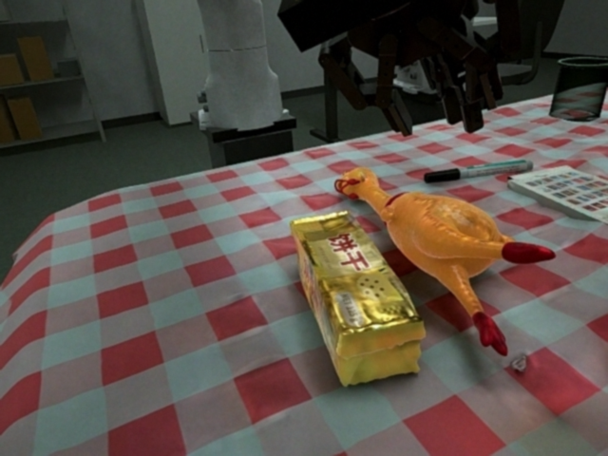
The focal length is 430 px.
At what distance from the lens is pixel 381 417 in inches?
10.30

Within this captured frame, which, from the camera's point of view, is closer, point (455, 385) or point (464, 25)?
point (455, 385)

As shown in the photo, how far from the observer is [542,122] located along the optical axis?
766mm

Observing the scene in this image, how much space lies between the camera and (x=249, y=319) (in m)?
0.349

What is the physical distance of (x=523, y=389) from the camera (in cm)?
27.2

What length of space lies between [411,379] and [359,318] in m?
0.059

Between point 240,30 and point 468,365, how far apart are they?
0.673m

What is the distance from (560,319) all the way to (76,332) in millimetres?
376

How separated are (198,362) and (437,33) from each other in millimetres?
280

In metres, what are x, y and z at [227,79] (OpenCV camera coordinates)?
(-0.139, -0.271, 0.792)

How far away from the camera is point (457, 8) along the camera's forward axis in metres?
0.281

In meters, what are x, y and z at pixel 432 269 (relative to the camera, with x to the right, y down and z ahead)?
(0.106, 0.034, 0.358)

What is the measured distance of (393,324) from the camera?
0.263 metres

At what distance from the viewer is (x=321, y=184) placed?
0.586m

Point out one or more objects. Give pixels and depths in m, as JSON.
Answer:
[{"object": "white card box", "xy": [554, 185], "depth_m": 0.509}, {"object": "dark cylindrical container", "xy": [570, 96], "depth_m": 0.751}, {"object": "yellow wrapped snack pack", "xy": [327, 250], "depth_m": 0.348}, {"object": "orange rubber chicken", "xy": [449, 241], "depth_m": 0.310}, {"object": "green marker", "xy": [466, 173], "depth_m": 0.564}]

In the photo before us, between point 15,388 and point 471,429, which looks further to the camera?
point 15,388

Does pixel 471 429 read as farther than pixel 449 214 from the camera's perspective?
No

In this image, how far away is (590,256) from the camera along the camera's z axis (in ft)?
1.283
